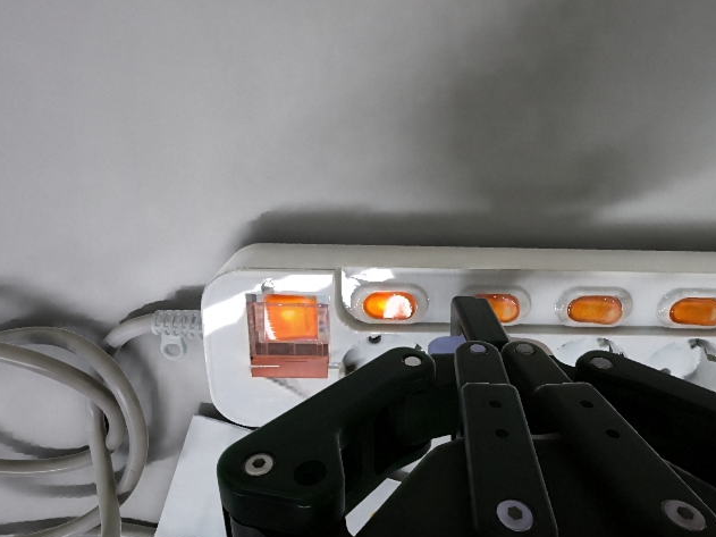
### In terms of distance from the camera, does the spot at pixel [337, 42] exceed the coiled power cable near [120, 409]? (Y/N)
N.

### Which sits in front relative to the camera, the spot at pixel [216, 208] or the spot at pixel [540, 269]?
The spot at pixel [540, 269].

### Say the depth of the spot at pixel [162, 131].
7.9 inches.

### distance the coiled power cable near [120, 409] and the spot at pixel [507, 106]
9.1 inches.

